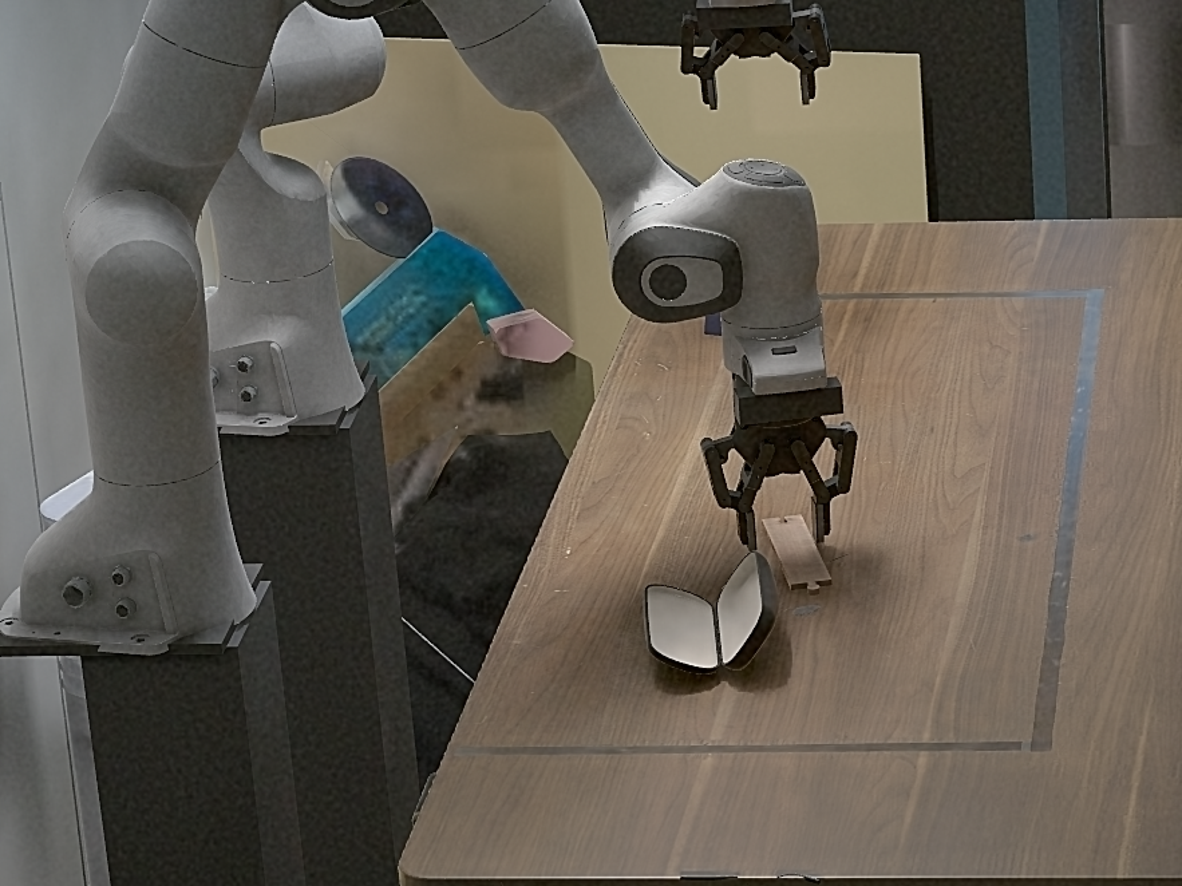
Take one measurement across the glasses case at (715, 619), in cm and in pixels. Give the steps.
Actual span ~ 11.6 cm
Edges: (646, 643), (778, 599)
Apparent span = sqrt((778 - 646)**2 + (643 - 599)**2) = 139 px
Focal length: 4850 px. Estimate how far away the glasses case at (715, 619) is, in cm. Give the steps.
Distance from the camera = focal length * actual span / apparent span = 4850 * 11.6 / 139 = 404.7 cm
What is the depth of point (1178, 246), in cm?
491.1
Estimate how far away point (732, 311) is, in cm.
414.6
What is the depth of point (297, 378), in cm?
461.1
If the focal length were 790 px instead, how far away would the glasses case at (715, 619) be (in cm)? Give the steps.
Distance from the camera = focal length * actual span / apparent span = 790 * 11.6 / 139 = 65.9 cm
